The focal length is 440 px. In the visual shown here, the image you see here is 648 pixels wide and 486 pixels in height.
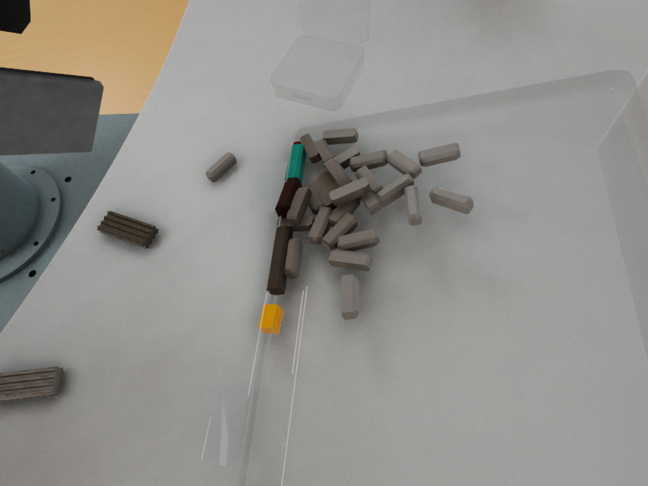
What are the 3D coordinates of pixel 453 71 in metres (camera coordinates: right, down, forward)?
(0.090, -0.118, 0.305)

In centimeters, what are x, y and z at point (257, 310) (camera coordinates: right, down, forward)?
(-3.6, 3.6, 23.9)

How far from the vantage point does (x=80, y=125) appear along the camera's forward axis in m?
0.165

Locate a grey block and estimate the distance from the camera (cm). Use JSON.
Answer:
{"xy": [334, 216], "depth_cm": 23.8}

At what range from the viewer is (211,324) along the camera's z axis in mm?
238

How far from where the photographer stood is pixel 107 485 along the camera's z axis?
207mm

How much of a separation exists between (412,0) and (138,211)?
0.260m

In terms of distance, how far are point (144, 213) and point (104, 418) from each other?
120mm

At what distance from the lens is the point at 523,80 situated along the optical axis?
0.295m

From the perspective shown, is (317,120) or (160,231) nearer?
(160,231)

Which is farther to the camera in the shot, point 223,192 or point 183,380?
point 223,192

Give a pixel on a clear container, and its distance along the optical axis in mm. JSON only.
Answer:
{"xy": [298, 77], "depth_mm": 318}

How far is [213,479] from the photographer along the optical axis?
203mm

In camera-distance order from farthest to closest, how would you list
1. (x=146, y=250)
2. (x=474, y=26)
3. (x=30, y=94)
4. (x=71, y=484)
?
(x=474, y=26) > (x=146, y=250) > (x=71, y=484) > (x=30, y=94)

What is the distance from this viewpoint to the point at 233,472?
0.203 m

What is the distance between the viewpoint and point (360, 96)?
304 millimetres

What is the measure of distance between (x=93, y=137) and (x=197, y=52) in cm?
20.4

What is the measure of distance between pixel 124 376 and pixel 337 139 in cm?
17.8

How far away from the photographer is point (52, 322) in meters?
0.249
